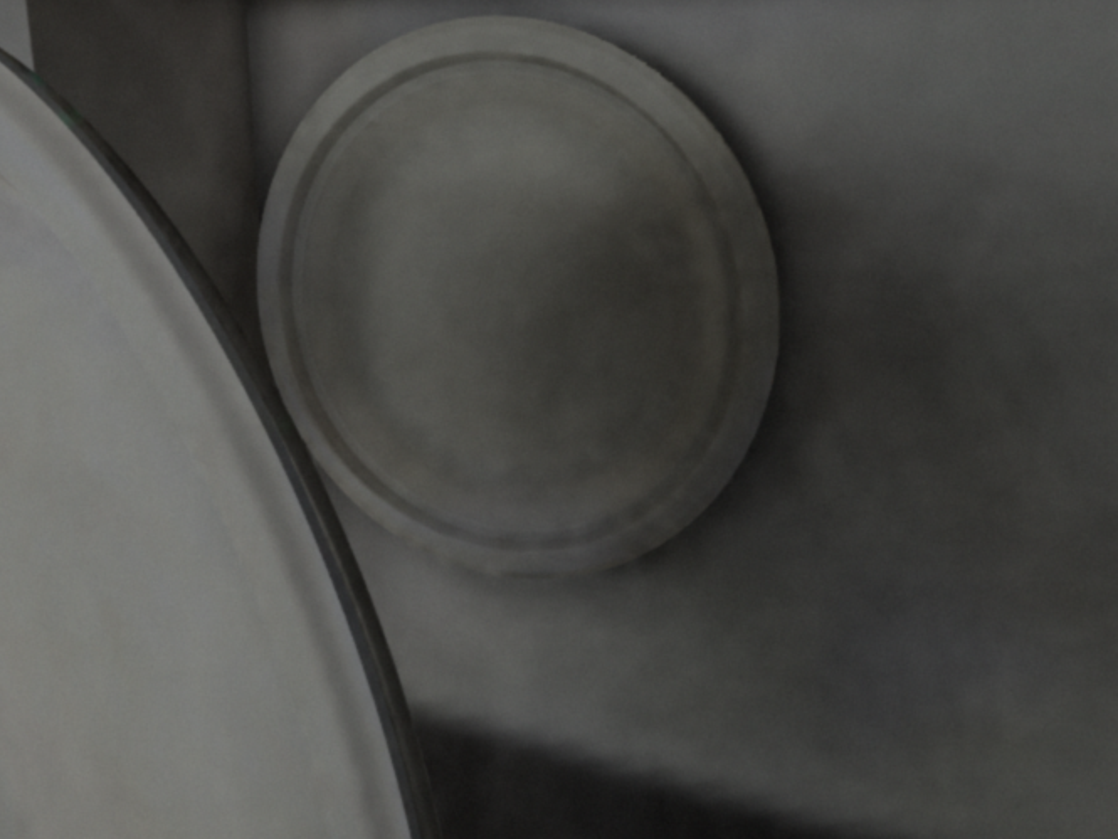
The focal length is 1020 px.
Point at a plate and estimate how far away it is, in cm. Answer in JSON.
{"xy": [436, 249], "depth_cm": 33.8}
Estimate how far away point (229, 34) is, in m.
0.34
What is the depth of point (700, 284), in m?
0.30
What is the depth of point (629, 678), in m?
0.35
